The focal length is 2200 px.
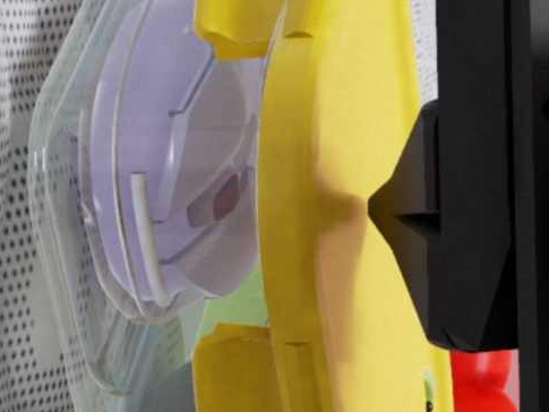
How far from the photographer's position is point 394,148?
20.02 inches

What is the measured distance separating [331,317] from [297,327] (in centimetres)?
2.4

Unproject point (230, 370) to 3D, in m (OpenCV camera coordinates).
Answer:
(-0.008, 0.031, 0.414)

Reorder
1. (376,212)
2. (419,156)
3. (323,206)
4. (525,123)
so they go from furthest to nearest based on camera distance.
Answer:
(376,212), (323,206), (419,156), (525,123)

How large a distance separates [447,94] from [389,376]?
12.9 centimetres

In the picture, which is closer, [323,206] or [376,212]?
[323,206]

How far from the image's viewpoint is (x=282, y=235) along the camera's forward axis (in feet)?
1.297

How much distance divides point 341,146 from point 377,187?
0.045 meters

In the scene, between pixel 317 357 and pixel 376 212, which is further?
pixel 376 212

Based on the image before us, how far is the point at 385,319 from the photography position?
49.1 centimetres

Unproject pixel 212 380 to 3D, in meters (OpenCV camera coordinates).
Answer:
(-0.012, 0.033, 0.415)

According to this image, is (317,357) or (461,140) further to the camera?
(317,357)

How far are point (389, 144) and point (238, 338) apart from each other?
106mm

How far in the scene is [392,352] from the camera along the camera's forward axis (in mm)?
499

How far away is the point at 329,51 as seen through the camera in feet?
1.371

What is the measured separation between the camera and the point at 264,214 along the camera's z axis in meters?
0.395

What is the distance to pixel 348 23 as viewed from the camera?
0.450m

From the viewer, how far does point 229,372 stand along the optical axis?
414 mm

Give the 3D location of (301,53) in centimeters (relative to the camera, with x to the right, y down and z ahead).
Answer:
(0.5, -2.8, 40.9)

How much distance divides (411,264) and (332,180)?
0.106 feet

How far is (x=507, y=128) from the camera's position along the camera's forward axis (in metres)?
0.363

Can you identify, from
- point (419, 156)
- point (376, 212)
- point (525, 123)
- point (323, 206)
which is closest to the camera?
point (525, 123)

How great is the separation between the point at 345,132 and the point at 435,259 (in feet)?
0.218
